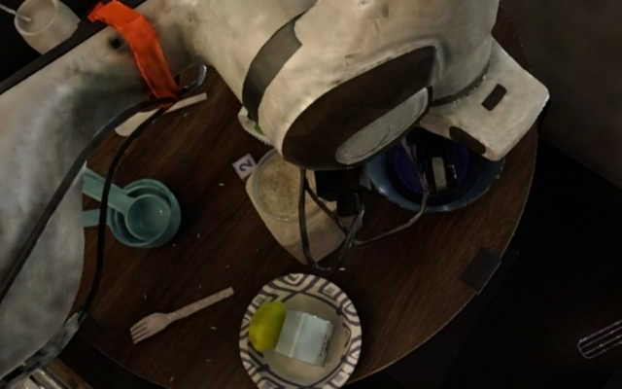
closer one (pixel <62, 176>, the light blue milk carton @ <304, 337>): pixel <62, 176>
distance from camera to the wooden fork @ <160, 320>: 29.2 inches
dist pixel <470, 53> to pixel <87, 9>: 70.7 inches
pixel <87, 9>/pixel <470, 53> farther from lens: pixel <87, 9>
